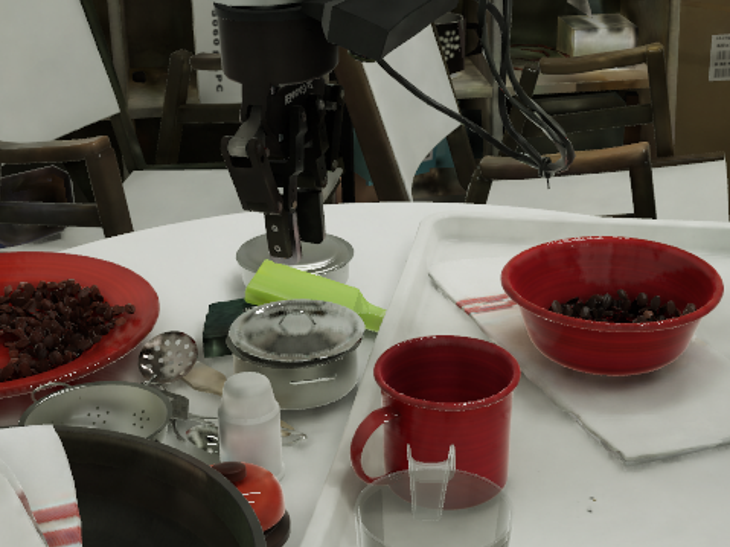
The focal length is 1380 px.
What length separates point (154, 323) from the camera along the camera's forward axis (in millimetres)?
1070

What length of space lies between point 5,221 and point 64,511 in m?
1.35

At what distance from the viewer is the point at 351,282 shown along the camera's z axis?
1.19 metres

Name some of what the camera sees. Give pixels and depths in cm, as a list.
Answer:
- transparent container (400, 517): 74.8 cm

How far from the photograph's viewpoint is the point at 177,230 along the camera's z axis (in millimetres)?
1304

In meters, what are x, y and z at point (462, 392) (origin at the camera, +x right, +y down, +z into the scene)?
(0.064, 0.078, 0.909)

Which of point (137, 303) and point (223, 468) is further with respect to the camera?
point (137, 303)

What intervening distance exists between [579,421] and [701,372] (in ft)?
0.38

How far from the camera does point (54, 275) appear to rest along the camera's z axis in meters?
1.17

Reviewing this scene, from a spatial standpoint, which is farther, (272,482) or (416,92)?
(416,92)

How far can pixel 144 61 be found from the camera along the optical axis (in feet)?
9.12

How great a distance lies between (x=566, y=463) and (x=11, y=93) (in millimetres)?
1596

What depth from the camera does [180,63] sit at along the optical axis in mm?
2391

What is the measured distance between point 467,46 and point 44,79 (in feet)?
2.93

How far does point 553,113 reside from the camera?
2.68 m

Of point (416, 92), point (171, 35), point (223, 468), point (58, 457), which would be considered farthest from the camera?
point (171, 35)

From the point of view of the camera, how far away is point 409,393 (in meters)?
0.90

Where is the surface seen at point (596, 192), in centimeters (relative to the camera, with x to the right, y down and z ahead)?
(38.5, -13.4, 228.1)
